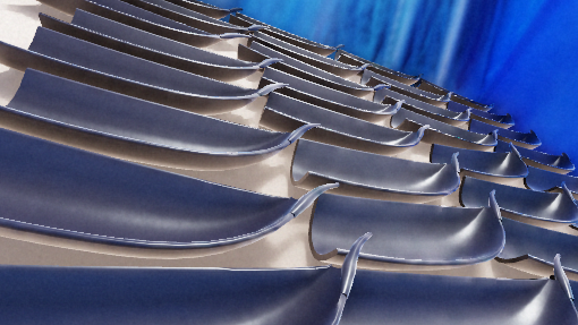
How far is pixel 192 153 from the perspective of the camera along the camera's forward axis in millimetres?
113

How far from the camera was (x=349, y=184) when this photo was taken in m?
0.133

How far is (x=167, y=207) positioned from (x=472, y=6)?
36.4 cm

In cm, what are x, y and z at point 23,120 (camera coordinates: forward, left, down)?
(10.0, 7.0, -1.1)

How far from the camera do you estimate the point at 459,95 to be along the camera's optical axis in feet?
1.285

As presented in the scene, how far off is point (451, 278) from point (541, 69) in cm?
34.7

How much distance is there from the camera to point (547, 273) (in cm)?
14.6

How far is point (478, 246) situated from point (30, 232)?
0.493 ft

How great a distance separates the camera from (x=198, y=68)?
6.98 inches

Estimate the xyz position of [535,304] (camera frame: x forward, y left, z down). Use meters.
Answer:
(0.128, -0.089, 0.051)

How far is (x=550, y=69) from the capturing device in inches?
14.03

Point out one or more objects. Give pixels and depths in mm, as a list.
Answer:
- finished moulding (138,130): 133 mm

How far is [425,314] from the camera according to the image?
0.110m

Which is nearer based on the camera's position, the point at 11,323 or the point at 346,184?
the point at 11,323

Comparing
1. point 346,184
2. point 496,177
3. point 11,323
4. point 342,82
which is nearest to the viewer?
point 11,323

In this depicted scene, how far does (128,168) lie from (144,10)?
15.3cm

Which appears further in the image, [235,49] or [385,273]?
[235,49]

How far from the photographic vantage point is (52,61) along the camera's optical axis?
0.418ft
